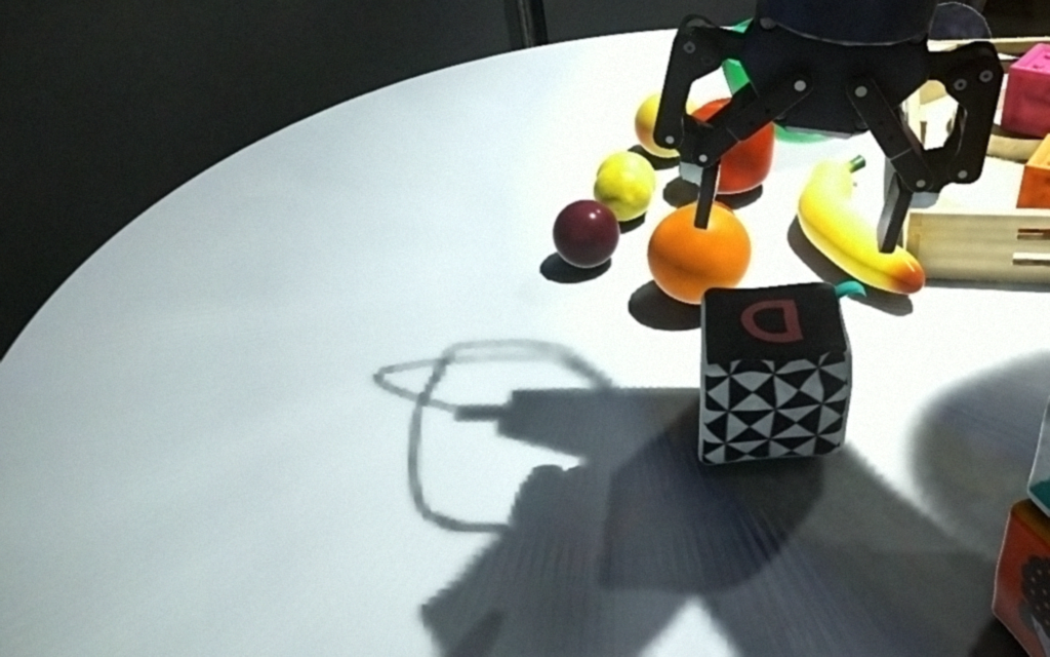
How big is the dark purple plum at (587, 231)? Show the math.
Physical span ≈ 5.1 cm
Edge pixels: (562, 257), (610, 209)
Span in the image = sqrt((610 - 562)^2 + (257 - 209)^2) = 68 px
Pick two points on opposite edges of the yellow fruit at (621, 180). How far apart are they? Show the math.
Physical span ≈ 5.2 cm
Edge pixels: (601, 163), (650, 205)
Span in the image = sqrt((650 - 601)^2 + (205 - 163)^2) = 65 px
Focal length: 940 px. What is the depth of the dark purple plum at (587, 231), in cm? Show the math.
Distance = focal length * physical span / span in the image = 940 * 5.1 / 68 = 70.5 cm
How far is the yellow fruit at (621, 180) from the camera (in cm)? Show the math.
Distance = focal length * physical span / span in the image = 940 * 5.2 / 65 = 75.2 cm
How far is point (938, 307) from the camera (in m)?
0.629
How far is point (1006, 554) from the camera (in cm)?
41.1
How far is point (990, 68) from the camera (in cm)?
39.9
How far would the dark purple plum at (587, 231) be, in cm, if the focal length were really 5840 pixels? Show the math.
Distance = focal length * physical span / span in the image = 5840 * 5.1 / 68 = 438.0 cm
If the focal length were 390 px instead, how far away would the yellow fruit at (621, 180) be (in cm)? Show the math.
Distance = focal length * physical span / span in the image = 390 * 5.2 / 65 = 31.2 cm
